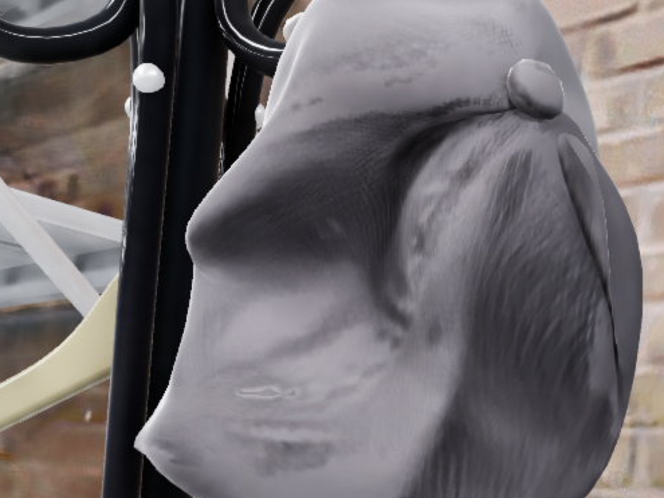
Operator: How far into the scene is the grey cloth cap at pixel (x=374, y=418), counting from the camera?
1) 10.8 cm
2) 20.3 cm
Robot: 2
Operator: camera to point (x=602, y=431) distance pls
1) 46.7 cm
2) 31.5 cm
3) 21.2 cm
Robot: 3
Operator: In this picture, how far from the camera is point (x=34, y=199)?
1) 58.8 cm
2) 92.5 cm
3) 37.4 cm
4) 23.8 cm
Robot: 2
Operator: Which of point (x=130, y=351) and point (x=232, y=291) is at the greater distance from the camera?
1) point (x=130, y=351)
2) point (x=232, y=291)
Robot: 1
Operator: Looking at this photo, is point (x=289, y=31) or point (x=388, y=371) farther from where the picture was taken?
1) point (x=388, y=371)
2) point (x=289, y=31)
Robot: 2
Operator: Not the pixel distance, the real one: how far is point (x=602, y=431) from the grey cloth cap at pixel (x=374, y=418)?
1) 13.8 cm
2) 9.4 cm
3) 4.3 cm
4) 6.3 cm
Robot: 4
